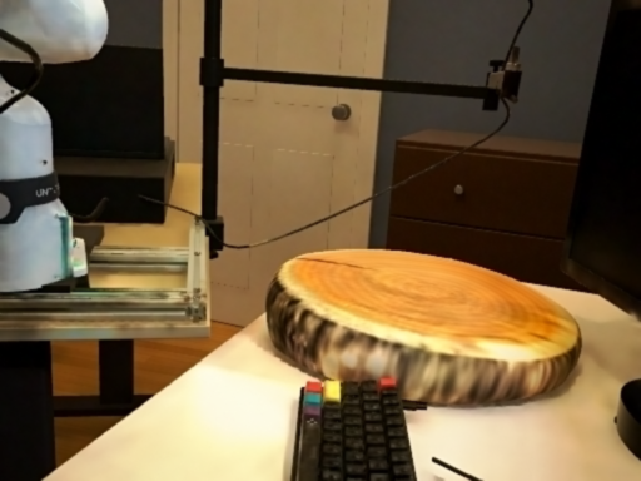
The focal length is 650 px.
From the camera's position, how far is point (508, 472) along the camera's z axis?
596 mm

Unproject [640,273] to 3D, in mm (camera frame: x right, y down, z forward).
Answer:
(359, 37, 730)

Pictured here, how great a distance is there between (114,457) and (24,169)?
1.334 ft

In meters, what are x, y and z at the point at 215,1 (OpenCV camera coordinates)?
(-0.184, -0.420, 1.146)

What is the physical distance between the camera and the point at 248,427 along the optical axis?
0.641 m

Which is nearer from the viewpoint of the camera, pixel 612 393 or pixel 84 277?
pixel 612 393

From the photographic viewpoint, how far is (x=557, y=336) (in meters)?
0.787

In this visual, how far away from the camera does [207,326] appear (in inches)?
33.85

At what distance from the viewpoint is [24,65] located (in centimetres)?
128.5

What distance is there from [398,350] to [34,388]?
0.525 meters

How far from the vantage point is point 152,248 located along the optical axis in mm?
1056

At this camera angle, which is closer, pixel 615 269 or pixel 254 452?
pixel 254 452

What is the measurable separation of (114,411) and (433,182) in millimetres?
1127

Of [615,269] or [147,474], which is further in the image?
[615,269]

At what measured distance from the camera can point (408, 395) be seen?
0.701 meters

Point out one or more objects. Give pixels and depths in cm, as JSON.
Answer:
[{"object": "round wood slice", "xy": [465, 333], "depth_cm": 73.3}]

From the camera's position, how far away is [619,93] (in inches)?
30.47

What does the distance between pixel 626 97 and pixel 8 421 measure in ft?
2.969
